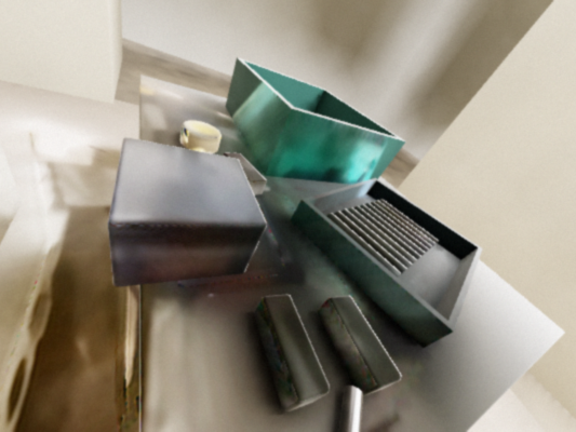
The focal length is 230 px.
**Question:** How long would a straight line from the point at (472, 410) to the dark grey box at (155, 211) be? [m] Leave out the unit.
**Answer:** 0.327

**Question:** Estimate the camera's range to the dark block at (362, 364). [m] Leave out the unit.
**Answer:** 0.190

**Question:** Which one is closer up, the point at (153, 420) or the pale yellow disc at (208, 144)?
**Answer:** point at (153, 420)

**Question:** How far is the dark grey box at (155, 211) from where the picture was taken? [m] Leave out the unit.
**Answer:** 0.155

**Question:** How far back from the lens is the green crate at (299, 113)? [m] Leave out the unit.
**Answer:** 0.358

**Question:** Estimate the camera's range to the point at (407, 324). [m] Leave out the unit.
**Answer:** 0.265

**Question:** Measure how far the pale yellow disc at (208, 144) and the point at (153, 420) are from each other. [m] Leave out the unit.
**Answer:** 0.350

